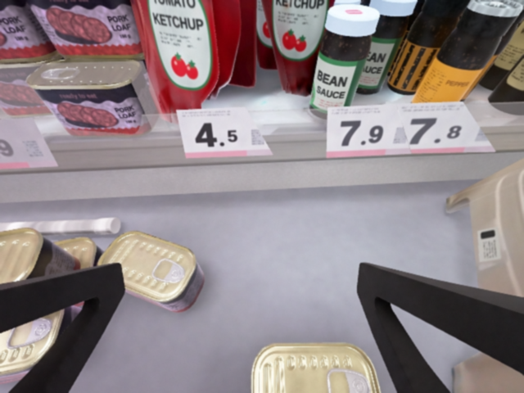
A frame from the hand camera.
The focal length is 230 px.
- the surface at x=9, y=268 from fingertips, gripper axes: left: 18.3 cm; down: 3.8 cm; forward: 7.1 cm
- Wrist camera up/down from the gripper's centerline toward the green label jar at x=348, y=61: up
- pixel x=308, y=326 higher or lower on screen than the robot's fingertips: lower
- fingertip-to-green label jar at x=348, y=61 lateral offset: right: 9.2 cm
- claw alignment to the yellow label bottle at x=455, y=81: right: 21.1 cm; up: 11.6 cm
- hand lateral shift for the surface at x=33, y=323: left: 19.3 cm
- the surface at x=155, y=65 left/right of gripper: left
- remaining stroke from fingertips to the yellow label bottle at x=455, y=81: 17.5 cm
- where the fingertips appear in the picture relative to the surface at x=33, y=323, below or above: above
